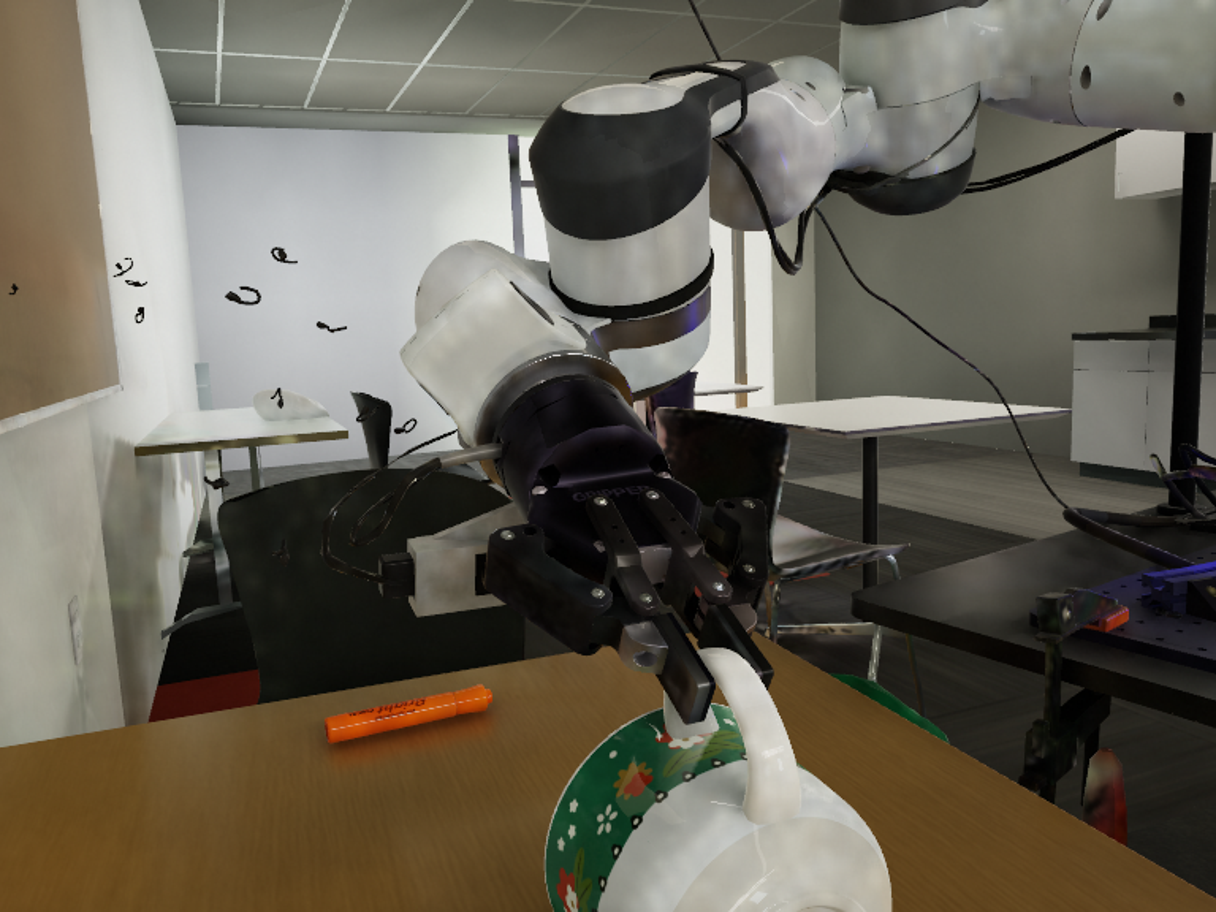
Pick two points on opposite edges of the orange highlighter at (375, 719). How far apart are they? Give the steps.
True size: about 9.5 cm
Opposite edges: (324, 731), (455, 702)
Size in the image = sqrt((455 - 324)^2 + (731 - 702)^2) = 134 px
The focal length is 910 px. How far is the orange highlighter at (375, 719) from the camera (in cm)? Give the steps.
Depth = focal length * true size / size in the image = 910 * 9.5 / 134 = 64.5 cm
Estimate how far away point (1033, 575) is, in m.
0.814
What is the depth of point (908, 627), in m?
0.727
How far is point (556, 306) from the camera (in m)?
0.523
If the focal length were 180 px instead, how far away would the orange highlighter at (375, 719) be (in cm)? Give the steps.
Depth = focal length * true size / size in the image = 180 * 9.5 / 134 = 12.8 cm
